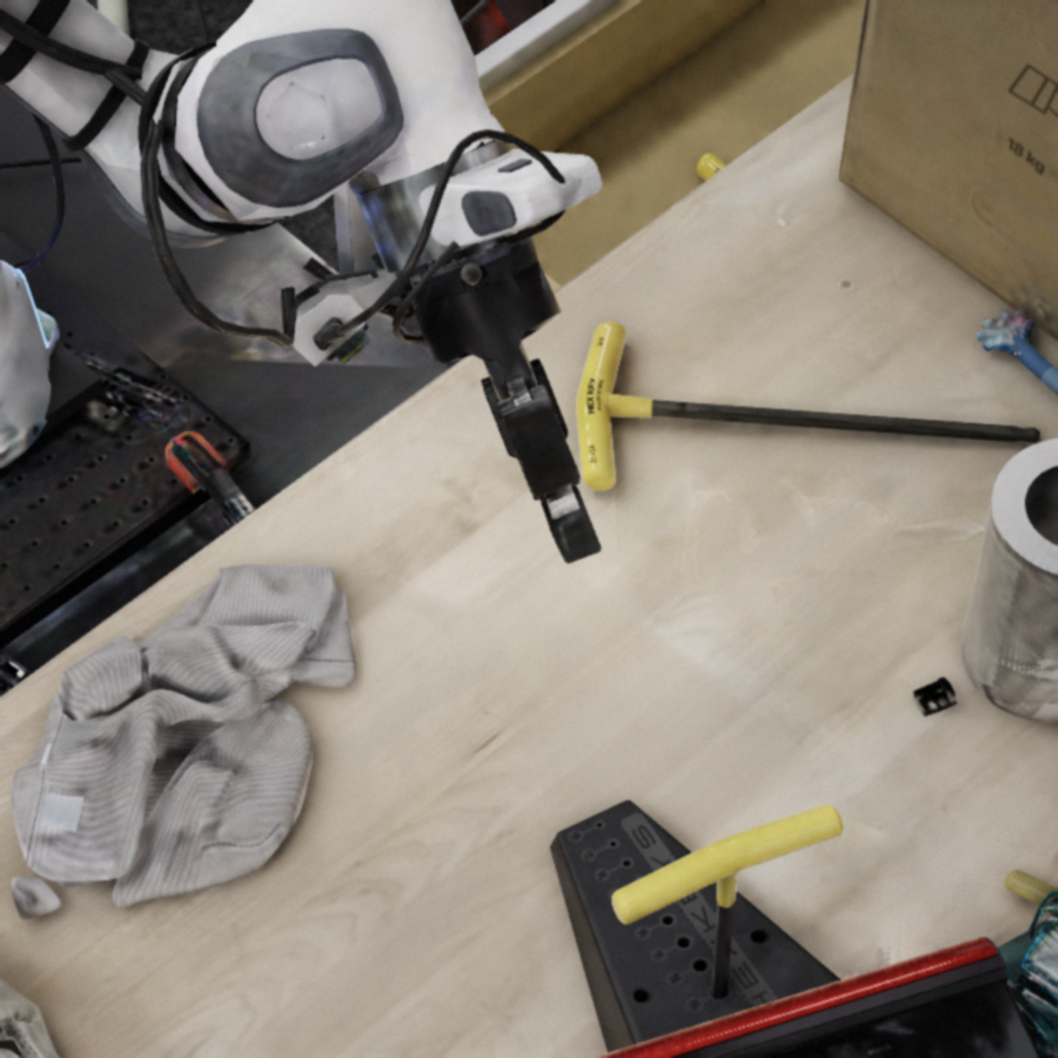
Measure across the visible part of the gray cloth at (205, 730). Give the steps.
Real span ≈ 16.2 cm
Endpoints: (69, 667), (308, 778)
Span in pixels = √((308 − 69)² + (778 − 667)²) = 264 px
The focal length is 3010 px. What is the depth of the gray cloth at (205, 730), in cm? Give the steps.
Depth = focal length × real span / span in pixels = 3010 × 16.2 / 264 = 184.7 cm
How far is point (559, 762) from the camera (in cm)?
180.2
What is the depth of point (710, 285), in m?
2.02
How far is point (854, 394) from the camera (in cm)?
196.5
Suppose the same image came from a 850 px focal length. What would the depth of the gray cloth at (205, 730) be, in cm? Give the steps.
Depth = focal length × real span / span in pixels = 850 × 16.2 / 264 = 52.2 cm
